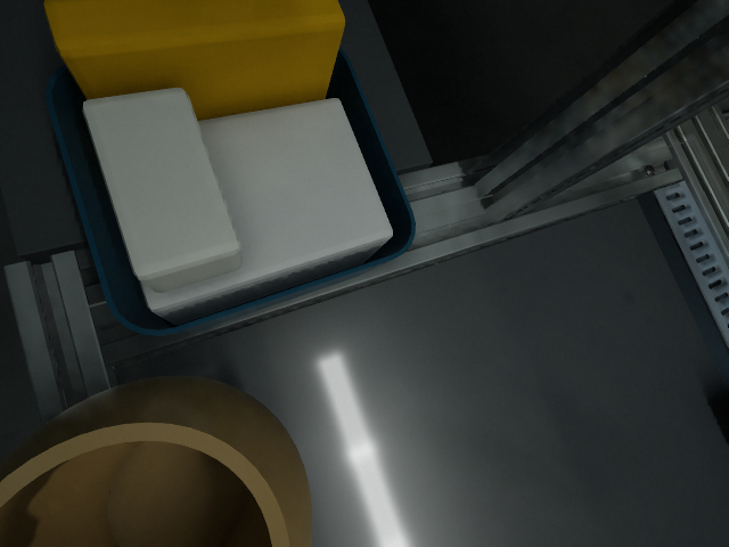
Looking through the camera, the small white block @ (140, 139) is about 12.7 cm away.
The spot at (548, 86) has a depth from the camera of 138.8 cm.
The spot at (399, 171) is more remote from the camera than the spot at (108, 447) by 8.9 cm.
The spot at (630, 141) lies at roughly 17.0 cm from the camera.
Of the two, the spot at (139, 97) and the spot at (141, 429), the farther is the spot at (139, 97).
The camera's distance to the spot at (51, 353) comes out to 18.0 cm.
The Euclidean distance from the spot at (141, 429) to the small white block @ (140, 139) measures 8.9 cm.
